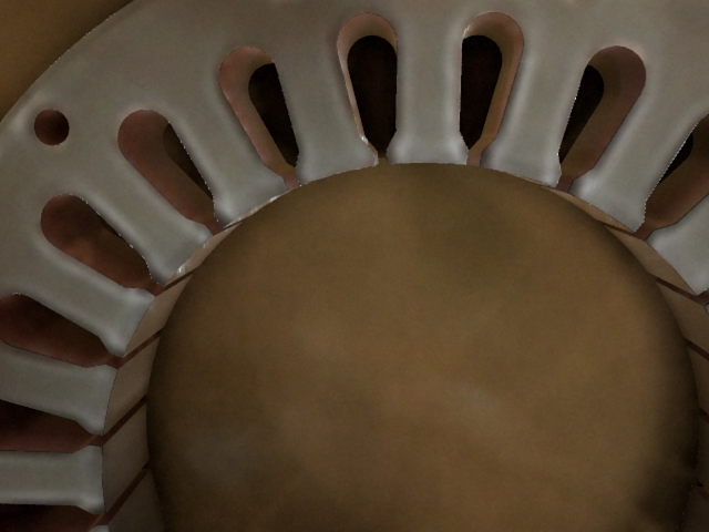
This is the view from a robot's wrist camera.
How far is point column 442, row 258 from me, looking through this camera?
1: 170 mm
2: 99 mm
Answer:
2: 99 mm
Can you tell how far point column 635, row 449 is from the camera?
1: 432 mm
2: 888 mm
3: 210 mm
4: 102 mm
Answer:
4: 102 mm
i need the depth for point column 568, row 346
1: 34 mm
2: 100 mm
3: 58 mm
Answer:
2: 100 mm
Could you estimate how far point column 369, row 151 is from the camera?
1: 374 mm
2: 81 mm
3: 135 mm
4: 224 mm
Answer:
2: 81 mm
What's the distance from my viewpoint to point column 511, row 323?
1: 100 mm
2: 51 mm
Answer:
1: 100 mm
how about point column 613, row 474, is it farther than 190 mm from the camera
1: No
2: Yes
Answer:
1: No
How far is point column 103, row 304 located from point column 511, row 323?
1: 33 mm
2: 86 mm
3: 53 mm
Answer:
3: 53 mm
